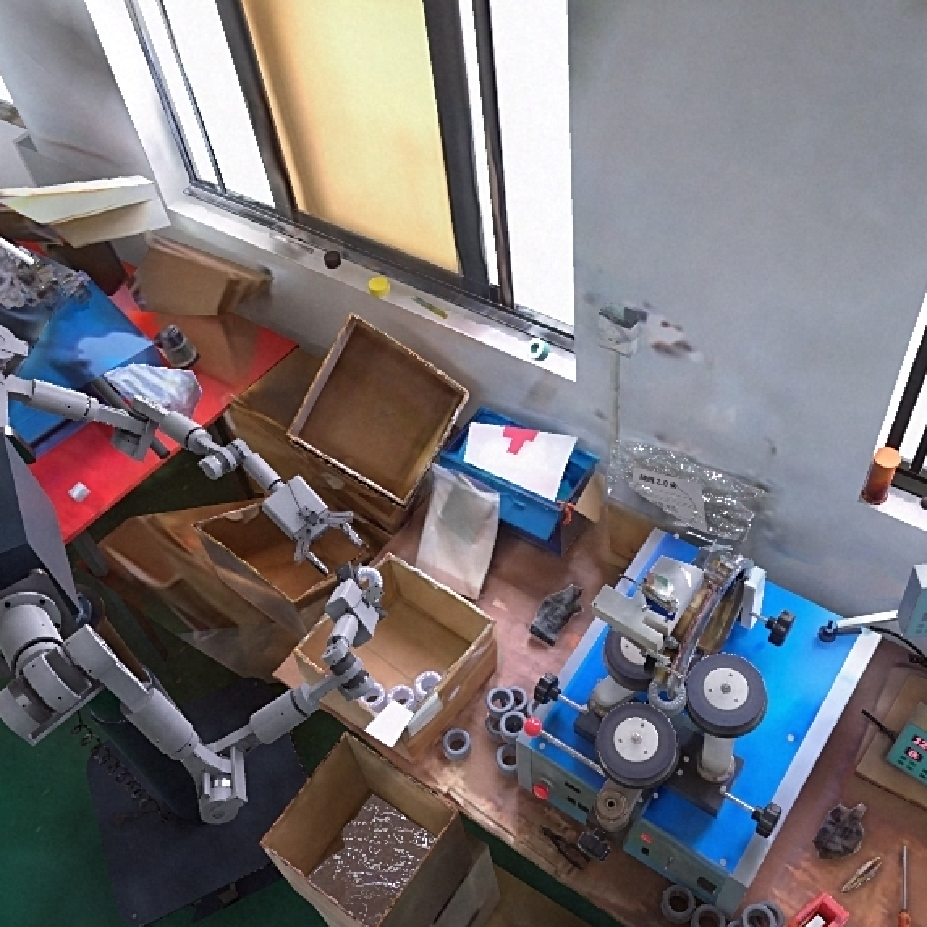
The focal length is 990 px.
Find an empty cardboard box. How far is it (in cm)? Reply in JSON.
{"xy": [390, 423], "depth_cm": 245.1}
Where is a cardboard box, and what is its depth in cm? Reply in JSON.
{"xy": [334, 780], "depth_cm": 220.3}
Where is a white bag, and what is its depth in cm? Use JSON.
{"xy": [444, 539], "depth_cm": 237.0}
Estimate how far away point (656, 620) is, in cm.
141.3
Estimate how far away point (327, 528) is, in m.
2.020
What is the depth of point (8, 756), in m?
3.011
